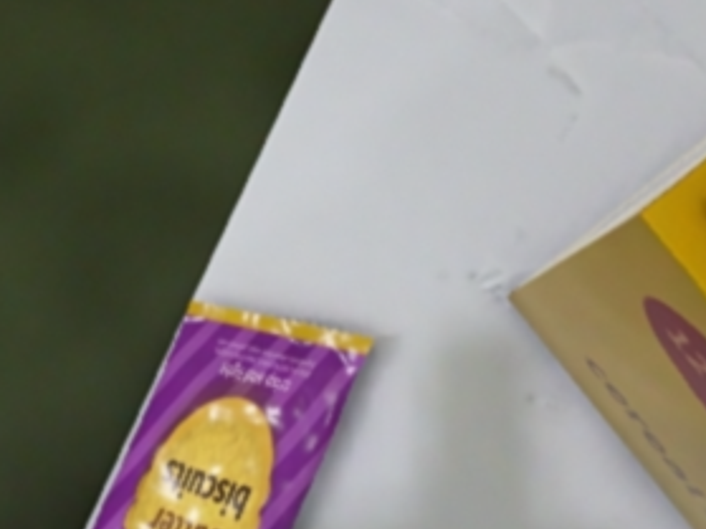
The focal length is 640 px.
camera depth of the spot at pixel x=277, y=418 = 23.9 cm
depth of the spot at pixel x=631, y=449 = 25.1 cm
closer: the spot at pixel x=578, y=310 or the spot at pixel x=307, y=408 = The spot at pixel x=578, y=310
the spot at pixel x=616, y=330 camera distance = 19.3 cm
